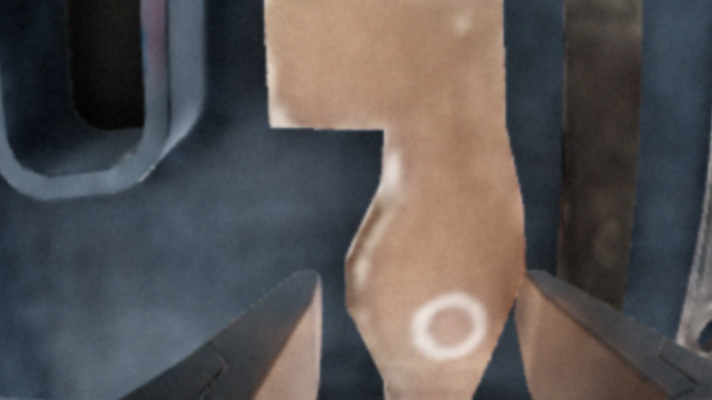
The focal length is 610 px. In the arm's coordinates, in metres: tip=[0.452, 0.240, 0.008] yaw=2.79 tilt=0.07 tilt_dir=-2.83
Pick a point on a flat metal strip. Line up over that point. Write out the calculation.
Flat metal strip: pixel (587, 244)
Going straight down, the gripper lands at: (392, 237)
Error right in the image ≈ 0.047 m
Error up in the image ≈ -0.002 m
Image right, in the arm's axes = (cos(yaw), sin(yaw)) = (cos(2.79), sin(2.79)) = (-0.939, 0.344)
Image up, in the arm's axes = (-sin(yaw), cos(yaw)) = (-0.344, -0.939)
Move = error right × image right + error up × image up = 0.047 × (-0.939, 0.344) + (-0.002) × (-0.344, -0.939) = (-0.043, 0.018) m
Goal = tip + move = (0.452, 0.240) + (-0.043, 0.018) = (0.409, 0.258) m
Length of the move = √((-0.043)² + 0.018²) = 0.047 m
Lined up already (within 0.02 m)? 0.047 ≥ 0.02, so no
